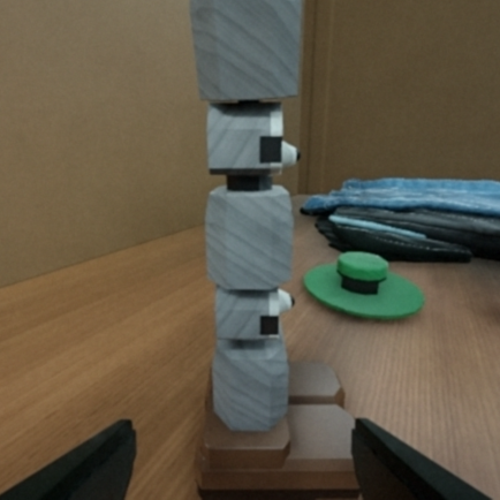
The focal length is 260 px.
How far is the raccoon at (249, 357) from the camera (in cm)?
9.1
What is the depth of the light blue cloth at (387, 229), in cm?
32.6
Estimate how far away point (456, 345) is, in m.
0.166
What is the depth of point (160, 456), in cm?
10.4
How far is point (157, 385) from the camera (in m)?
0.137
